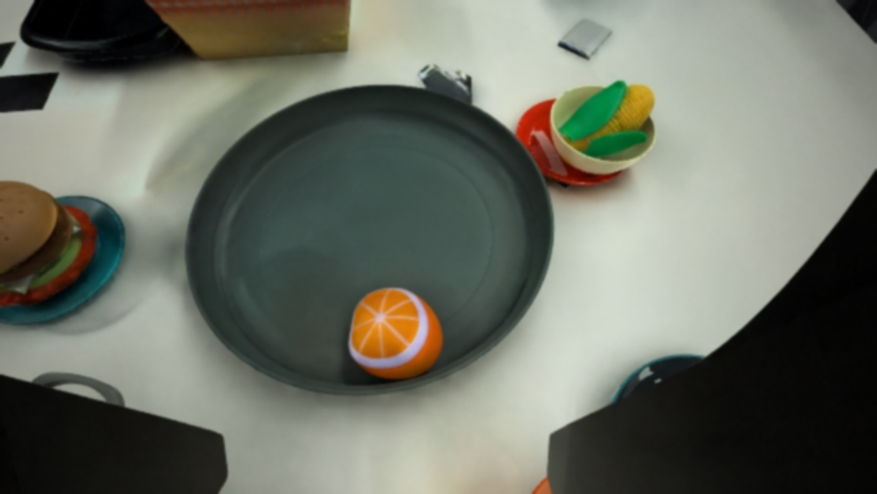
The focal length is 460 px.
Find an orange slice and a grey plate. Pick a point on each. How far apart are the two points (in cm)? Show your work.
Orange slice: pixel (399, 327), depth ≈ 26.3 cm
Grey plate: pixel (344, 212), depth ≈ 35.4 cm
Difference across the image ≈ 8.8 cm
Depth difference = 35.4 - 26.3 = 9.1 cm
Distance = sqrt(difference across the image^2 + depth difference^2) = sqrt(8.8^2 + 9.1^2) = 12.7 cm
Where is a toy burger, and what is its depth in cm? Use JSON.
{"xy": [22, 286], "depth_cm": 29.8}
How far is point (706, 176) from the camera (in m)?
0.380
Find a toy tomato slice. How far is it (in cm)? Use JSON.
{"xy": [48, 291], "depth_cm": 30.7}
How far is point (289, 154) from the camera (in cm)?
38.2
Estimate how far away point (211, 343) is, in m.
0.310
